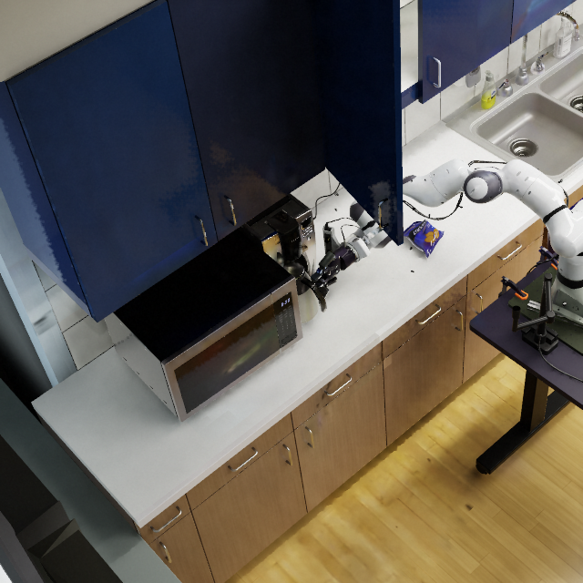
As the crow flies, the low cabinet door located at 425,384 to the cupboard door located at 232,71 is 1.76 m.
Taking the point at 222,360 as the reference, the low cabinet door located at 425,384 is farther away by 0.78 m.
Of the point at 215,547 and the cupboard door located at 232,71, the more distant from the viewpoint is the point at 215,547.
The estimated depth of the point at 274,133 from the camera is 3.04 m.
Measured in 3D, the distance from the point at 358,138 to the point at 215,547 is 1.56 m.
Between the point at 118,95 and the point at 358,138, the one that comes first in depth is the point at 118,95.
